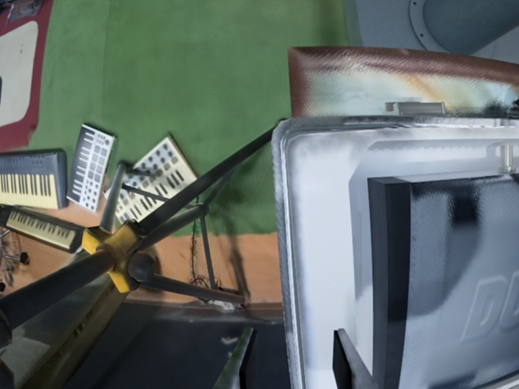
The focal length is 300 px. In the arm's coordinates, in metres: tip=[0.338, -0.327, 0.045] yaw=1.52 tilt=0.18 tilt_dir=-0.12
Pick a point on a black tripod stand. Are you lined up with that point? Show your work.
Black tripod stand: pixel (32, 301)
Spot straight below the gripper: (295, 297)
Error right in the image: about -0.291 m
Error up in the image: about -0.033 m
Image right, in the arm's axes = (cos(yaw), sin(yaw)) = (cos(1.52), sin(1.52)) = (0.051, 0.999)
Image up, in the arm's axes = (-sin(yaw), cos(yaw)) = (-0.999, 0.051)
Move = error right * image right + error up * image up = -0.291 * (0.051, 0.999) + (-0.033) * (-0.999, 0.051) = (0.018, -0.292) m
Target = tip + move = (0.338, -0.327) + (0.018, -0.292) = (0.356, -0.619) m
Length of the move = sqrt(0.018^2 + (-0.292)^2) = 0.293 m
Lined up (within 0.02 m)? 0.293 >= 0.02, so no
